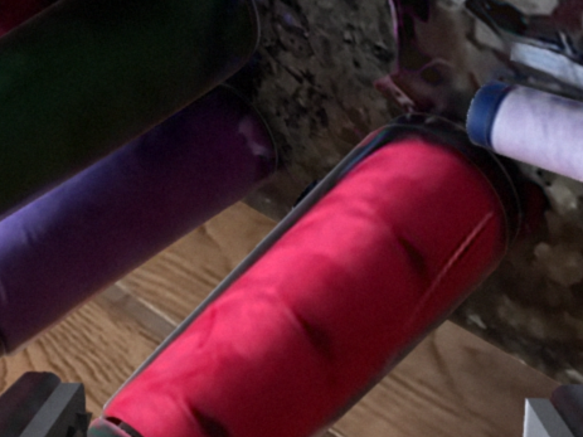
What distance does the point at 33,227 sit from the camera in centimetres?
27.4

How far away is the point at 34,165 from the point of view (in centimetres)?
24.2

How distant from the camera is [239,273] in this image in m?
0.228

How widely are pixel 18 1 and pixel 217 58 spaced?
0.197 ft

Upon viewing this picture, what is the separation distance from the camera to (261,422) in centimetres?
20.6

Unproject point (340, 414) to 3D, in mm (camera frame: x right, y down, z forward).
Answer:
(12, 47, 224)

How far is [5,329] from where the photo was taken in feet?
0.873

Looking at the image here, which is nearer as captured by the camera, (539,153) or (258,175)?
(539,153)

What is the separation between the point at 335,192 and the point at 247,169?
7.4 centimetres

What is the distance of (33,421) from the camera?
7.7 cm

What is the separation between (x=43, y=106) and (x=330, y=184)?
7.5cm

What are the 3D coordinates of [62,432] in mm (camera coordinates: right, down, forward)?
(-19, 18, 79)

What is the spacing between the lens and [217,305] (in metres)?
0.221

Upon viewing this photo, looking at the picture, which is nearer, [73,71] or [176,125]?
[73,71]

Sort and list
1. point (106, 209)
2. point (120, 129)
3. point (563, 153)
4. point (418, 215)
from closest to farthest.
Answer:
point (563, 153), point (418, 215), point (120, 129), point (106, 209)

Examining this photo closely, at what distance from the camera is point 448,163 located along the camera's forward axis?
23.8 cm

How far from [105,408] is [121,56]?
9.4cm
